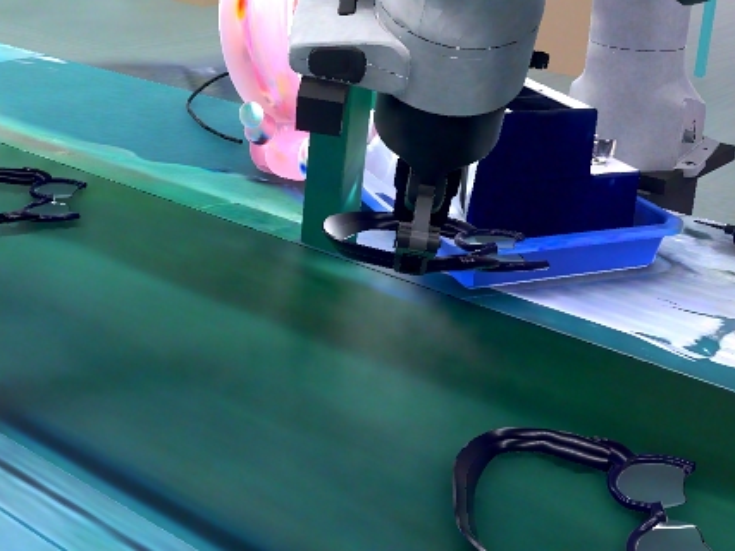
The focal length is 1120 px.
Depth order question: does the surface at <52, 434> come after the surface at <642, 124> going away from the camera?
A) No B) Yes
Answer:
A
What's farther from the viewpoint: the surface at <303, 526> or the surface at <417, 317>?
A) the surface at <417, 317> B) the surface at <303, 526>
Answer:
A
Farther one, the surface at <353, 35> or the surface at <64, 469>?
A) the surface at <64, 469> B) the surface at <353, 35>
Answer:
A
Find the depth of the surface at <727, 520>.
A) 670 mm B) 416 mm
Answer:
A
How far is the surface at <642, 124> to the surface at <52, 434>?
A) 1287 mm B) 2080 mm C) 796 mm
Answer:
C
